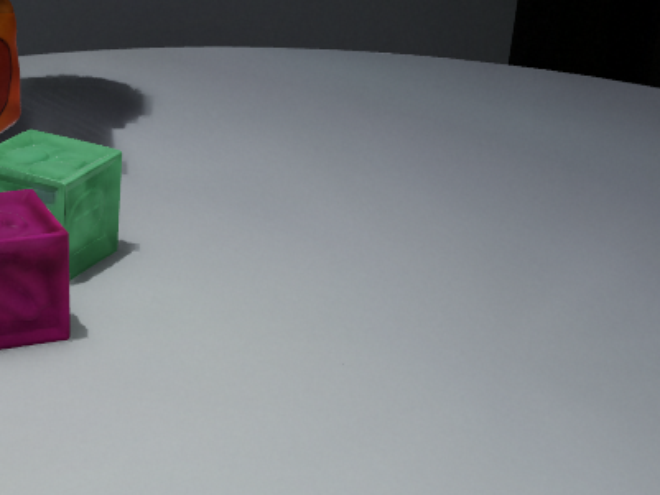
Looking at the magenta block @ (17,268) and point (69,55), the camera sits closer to the magenta block @ (17,268).
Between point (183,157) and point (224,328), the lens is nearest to point (224,328).
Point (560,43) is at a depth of 1824 millimetres.
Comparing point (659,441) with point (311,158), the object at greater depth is point (311,158).
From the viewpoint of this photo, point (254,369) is 661 millimetres away.
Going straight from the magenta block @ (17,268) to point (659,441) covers 280 millimetres.
